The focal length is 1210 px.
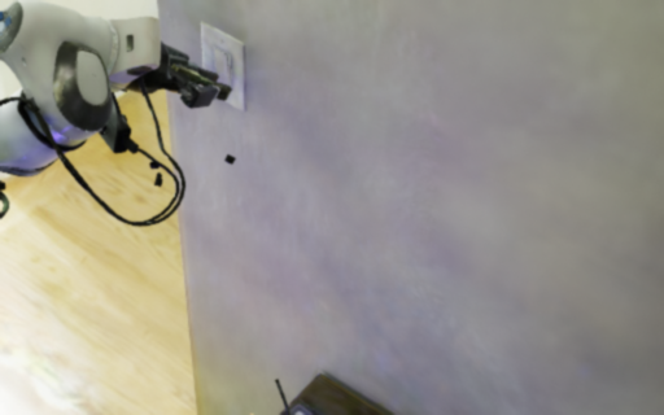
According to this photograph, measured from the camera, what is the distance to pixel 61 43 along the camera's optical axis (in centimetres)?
143.6

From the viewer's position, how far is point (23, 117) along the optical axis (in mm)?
1431

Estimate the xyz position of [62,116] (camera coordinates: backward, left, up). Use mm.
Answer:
(-1410, 314, 107)

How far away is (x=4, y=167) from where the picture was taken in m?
1.481

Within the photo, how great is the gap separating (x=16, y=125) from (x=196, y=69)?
0.311 meters

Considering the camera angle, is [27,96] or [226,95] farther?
[226,95]

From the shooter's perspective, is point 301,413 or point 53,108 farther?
point 301,413

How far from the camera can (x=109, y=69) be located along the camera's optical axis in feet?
4.948

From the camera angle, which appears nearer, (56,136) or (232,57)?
(56,136)

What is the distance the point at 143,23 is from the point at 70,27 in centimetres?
9.3

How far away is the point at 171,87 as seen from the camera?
1.597 metres

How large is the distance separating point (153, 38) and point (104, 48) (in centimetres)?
6.2

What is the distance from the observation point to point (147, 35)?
149.6 centimetres

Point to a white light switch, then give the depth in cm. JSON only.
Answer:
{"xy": [218, 40], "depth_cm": 168.1}

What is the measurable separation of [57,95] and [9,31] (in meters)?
0.096

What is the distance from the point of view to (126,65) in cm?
150.2

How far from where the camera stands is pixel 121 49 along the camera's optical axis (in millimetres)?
1508

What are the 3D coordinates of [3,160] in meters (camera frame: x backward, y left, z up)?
(-1.467, 0.399, 0.057)
